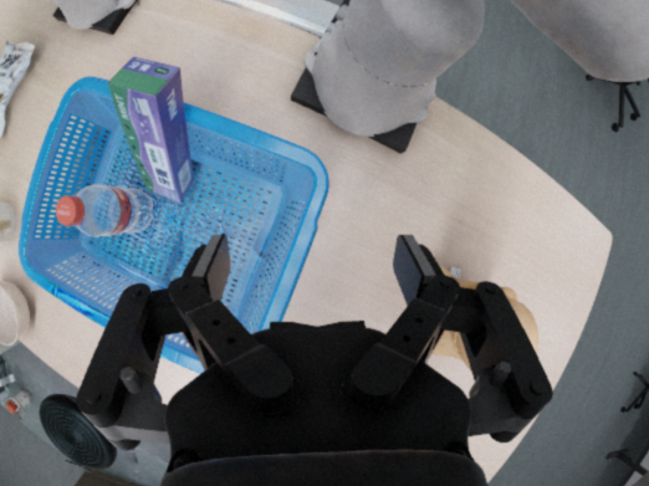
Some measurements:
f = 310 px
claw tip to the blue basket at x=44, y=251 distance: 39.8 centimeters
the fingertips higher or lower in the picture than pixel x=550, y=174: lower
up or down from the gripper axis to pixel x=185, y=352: down
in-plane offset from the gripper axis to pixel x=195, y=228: left: 15.0 centimeters, down: 10.9 centimeters
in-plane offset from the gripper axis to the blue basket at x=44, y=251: left: 36.1 centimeters, down: 10.5 centimeters
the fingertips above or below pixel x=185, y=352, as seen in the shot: above
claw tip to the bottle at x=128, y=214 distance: 25.9 centimeters
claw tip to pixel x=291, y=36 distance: 37.5 centimeters
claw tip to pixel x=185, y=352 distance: 24.3 centimeters
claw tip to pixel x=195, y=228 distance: 28.7 centimeters
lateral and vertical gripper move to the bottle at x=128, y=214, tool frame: left: 20.4 centimeters, down: 5.6 centimeters
